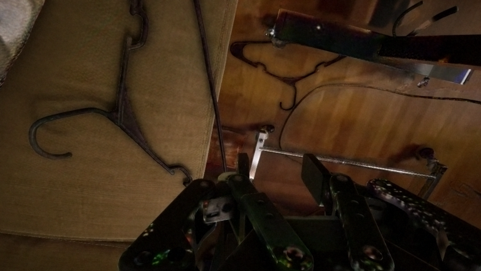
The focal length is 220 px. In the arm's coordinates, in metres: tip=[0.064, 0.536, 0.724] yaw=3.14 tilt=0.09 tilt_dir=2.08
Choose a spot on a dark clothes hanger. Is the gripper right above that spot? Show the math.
Dark clothes hanger: pixel (120, 114)
Spot straight below the gripper: (234, 69)
Gap right in the image ≈ -0.170 m
Gap up in the image ≈ -0.002 m
Image right, in the arm's axes = (cos(yaw), sin(yaw)) = (cos(3.14), sin(3.14)) = (-1.000, 0.002)
Image up, in the arm's axes = (-sin(yaw), cos(yaw)) = (-0.002, -1.000)
Move = gap right × image right + gap up × image up = -0.170 × (-1.000, 0.002) + (-0.002) × (-0.002, -1.000) = (0.170, 0.002) m
Goal = tip + move = (0.064, 0.536) + (0.170, 0.002) = (0.234, 0.538) m
Distance to move = √(0.170² + 0.002²) = 0.170 m
Lined up (within 0.02 m)? 0.170 ≥ 0.02, so no
